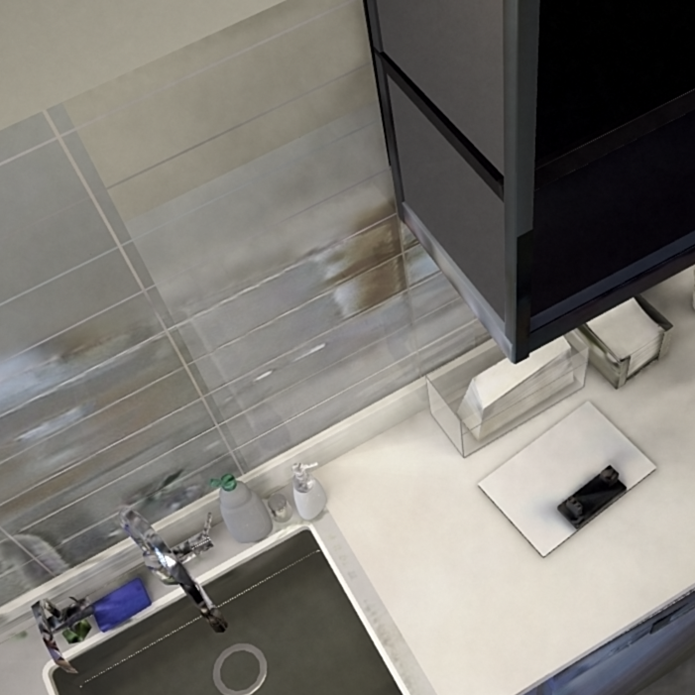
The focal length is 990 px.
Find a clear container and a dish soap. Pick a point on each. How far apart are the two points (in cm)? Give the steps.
Clear container: at (465, 433), depth ≈ 194.6 cm
Dish soap: at (234, 507), depth ≈ 184.5 cm
Difference across the image ≈ 45.7 cm
Depth difference = 194.6 − 184.5 = 10.1 cm
Total distance = √(difference across the image² + depth difference²) = √(45.7² + 10.1²) = 46.8 cm
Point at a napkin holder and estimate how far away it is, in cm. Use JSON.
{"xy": [615, 369], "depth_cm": 201.8}
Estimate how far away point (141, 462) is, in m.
1.730
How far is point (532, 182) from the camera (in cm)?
110.0
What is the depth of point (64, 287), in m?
1.329
